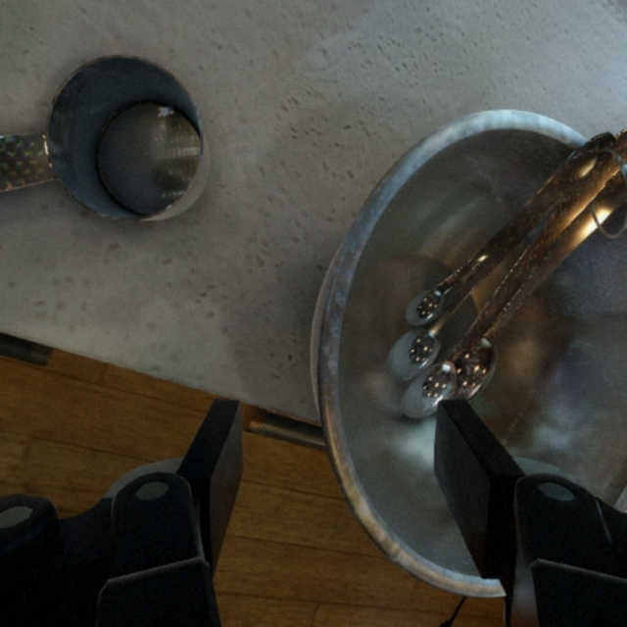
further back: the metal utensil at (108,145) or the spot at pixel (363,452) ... The spot at pixel (363,452).
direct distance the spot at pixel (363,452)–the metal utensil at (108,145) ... 6.9 inches.
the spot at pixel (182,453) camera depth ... 43.3 inches.
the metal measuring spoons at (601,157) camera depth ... 7.7 inches.
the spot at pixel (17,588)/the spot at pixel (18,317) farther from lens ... The spot at pixel (18,317).
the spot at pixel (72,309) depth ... 7.2 inches.
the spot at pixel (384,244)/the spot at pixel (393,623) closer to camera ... The spot at pixel (384,244).
